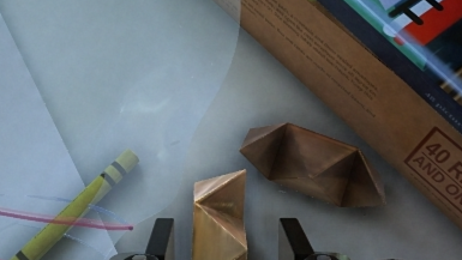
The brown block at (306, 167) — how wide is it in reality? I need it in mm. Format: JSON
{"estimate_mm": 28}
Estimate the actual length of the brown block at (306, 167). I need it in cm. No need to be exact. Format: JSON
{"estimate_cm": 6}
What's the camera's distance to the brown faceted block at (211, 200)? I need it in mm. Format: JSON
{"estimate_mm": 201}
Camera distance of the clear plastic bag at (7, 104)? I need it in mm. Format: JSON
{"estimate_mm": 172}
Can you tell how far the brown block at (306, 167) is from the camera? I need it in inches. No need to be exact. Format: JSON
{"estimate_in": 8}
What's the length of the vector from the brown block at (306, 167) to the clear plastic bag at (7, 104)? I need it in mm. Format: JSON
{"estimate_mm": 118}
